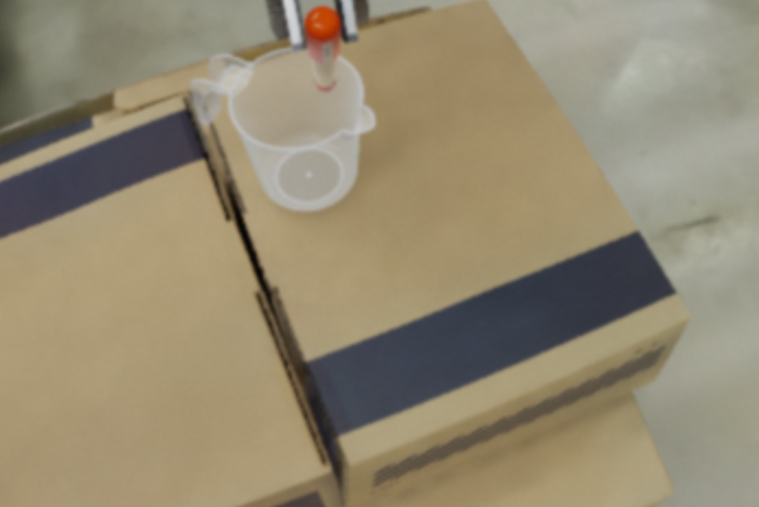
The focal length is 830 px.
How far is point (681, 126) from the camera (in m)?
1.491
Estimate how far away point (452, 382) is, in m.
0.500
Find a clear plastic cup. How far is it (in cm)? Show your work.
Position in the image: (314, 137)
Edges: (246, 61), (355, 180)
Size in the image = sqrt((355 - 246)**2 + (180 - 61)**2) = 161 px
True size ~ 10.5 cm
Depth = focal length * true size / size in the image = 830 * 10.5 / 161 = 54.1 cm
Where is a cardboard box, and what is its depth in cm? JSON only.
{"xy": [106, 284], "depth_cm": 53.8}
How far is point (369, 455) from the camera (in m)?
0.479
